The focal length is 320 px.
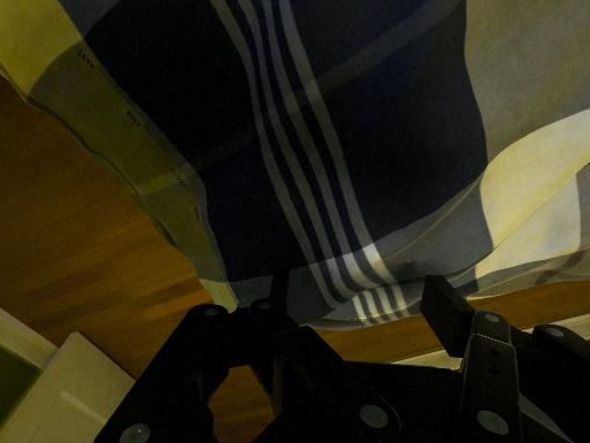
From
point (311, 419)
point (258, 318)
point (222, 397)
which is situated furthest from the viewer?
point (222, 397)

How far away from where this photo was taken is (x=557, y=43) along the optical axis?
0.418 feet

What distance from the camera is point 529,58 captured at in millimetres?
129

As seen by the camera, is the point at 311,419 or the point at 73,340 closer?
the point at 311,419

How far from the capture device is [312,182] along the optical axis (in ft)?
0.52

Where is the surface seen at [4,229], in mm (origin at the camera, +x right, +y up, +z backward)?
(-934, -29, -1030)

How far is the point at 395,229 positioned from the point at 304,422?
10.2 centimetres

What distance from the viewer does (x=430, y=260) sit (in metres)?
0.18

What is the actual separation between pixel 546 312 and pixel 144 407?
1.53 metres

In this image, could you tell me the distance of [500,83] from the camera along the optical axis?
13.2 centimetres

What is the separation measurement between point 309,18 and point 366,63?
28 mm

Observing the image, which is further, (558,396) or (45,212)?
(45,212)

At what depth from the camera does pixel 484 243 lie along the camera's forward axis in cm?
18.0

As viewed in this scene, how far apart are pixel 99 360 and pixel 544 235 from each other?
159.5 cm

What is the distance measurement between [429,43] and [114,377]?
167.6 cm

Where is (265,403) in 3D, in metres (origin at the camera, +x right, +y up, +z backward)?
(-0.154, -0.947, -1.601)

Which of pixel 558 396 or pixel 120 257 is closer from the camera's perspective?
pixel 558 396

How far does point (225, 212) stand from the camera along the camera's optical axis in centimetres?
19.1

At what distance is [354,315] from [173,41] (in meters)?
0.23

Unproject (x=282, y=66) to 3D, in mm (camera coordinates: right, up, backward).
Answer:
(-5, 66, -140)

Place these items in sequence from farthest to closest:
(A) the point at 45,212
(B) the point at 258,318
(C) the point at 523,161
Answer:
1. (A) the point at 45,212
2. (C) the point at 523,161
3. (B) the point at 258,318

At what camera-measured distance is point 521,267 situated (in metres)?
0.23

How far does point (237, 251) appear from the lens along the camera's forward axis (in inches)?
7.39
